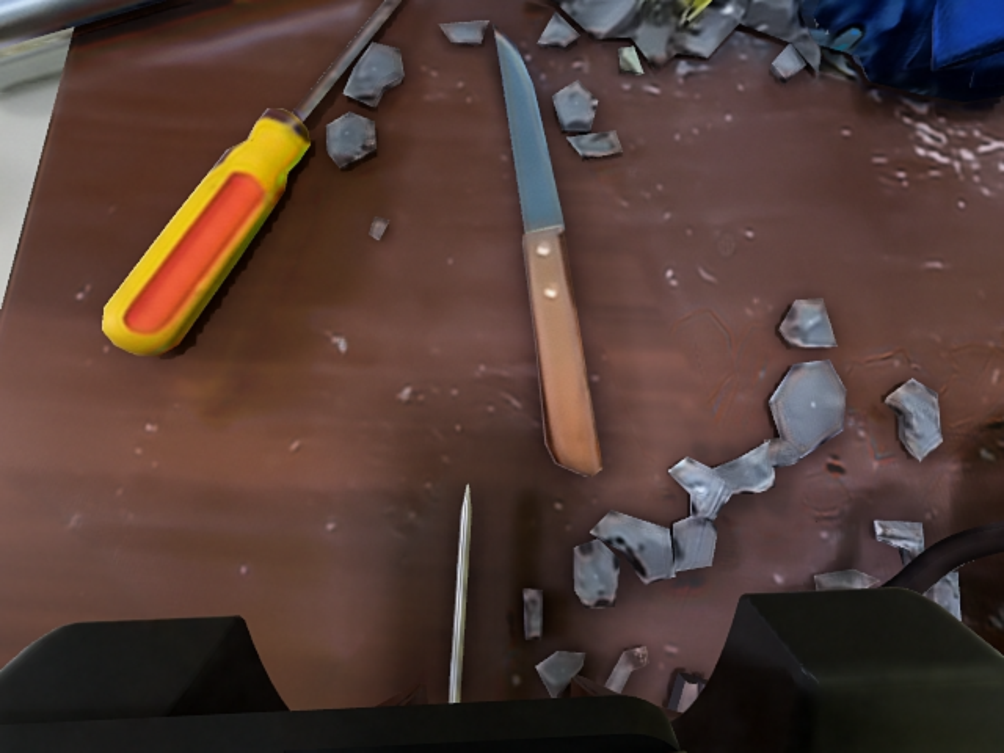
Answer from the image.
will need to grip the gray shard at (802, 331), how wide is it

20 millimeters

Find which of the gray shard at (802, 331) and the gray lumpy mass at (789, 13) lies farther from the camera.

the gray lumpy mass

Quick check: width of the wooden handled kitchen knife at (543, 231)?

19 millimeters

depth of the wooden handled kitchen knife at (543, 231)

218 millimeters

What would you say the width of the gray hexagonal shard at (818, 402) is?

36 millimeters

